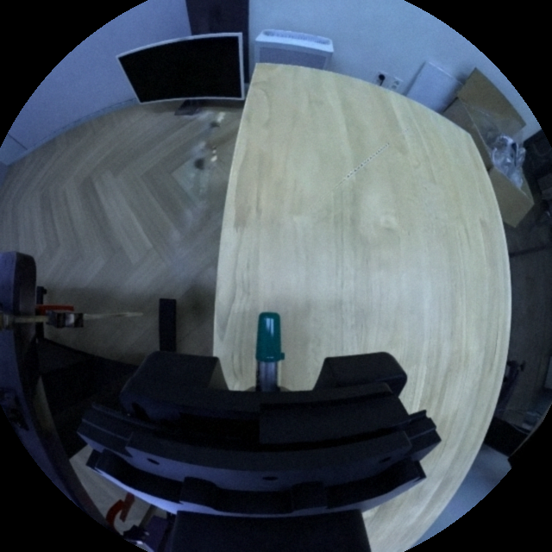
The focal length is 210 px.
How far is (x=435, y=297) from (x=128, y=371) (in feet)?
3.539

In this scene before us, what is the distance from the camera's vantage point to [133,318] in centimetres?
81.8

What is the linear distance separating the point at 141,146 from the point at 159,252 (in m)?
0.745

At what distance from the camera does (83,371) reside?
613mm

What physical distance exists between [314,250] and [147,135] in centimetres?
142.2

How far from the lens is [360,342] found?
187mm

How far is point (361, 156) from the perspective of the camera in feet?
0.702

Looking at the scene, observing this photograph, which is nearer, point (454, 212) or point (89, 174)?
point (454, 212)

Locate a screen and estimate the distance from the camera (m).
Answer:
[222,60], 0.584 m

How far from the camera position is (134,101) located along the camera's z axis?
3.081 ft

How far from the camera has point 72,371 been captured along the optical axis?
1.767 ft

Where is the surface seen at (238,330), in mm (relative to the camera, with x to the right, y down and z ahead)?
(-33, 49, 180)

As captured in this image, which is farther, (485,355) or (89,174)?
(89,174)

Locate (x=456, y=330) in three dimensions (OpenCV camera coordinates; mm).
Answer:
(238, 72, 197)

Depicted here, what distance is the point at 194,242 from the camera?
881 mm

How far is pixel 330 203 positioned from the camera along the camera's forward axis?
202 mm

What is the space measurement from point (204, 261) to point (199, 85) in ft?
3.179

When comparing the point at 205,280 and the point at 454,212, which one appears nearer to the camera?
the point at 454,212
